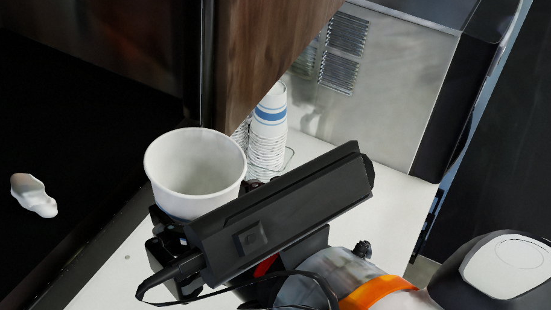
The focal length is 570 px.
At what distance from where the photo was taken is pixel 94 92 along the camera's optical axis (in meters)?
0.66

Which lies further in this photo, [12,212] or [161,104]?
[161,104]

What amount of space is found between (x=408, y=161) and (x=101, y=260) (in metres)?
1.11

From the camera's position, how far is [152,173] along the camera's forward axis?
0.51 m

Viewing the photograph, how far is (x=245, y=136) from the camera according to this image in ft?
4.54

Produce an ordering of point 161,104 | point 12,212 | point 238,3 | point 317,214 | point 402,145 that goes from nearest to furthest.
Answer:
point 317,214 < point 12,212 < point 238,3 < point 161,104 < point 402,145

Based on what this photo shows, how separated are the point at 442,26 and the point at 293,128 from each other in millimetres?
536

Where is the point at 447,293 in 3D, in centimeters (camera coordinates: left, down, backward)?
(-10.2, 8.2, -33.9)

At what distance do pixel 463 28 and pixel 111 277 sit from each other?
93.2 centimetres

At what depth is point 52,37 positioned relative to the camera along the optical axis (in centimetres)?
70.5

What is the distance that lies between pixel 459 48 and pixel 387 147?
0.35m

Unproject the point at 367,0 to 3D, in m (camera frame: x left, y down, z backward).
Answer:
(-0.209, -0.350, -1.299)

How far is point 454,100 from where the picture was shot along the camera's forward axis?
1.35 metres

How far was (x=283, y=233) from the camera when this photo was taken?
1.160 ft

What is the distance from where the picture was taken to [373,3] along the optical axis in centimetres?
129.4

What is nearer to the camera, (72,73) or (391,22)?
(72,73)

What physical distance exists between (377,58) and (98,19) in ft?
2.81

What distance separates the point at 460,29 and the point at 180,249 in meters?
0.97

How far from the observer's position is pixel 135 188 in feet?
1.82

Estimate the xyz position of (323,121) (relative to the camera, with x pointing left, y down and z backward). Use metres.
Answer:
(-0.132, -0.091, -1.571)

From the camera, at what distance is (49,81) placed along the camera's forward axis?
662 millimetres

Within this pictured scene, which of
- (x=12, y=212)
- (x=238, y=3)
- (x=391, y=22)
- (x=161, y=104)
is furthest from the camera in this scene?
(x=391, y=22)

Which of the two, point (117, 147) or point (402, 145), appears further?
point (402, 145)
